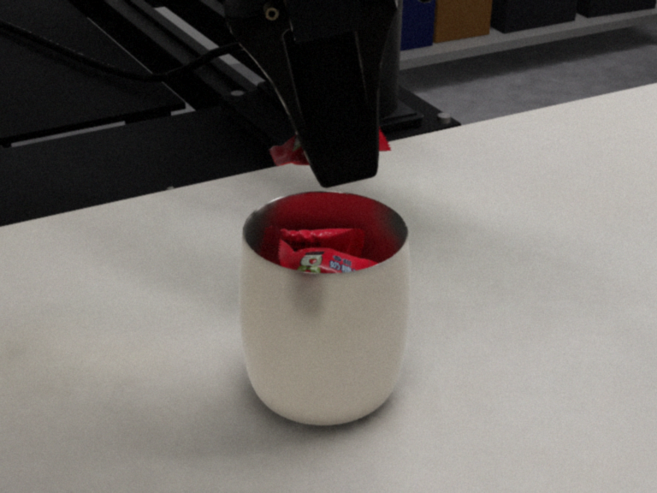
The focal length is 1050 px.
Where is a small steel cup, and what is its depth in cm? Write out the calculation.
Position in the image: (296, 355)
Endpoints: (324, 191), (324, 425)
Size in pixels = 425 − 191 = 234 px
Real size ≈ 9.7 cm
Depth = focal length × real size / size in pixels = 1050 × 9.7 / 234 = 43.5 cm
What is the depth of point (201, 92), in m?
0.777
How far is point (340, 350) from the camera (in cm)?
40.3
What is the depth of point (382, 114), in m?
0.679
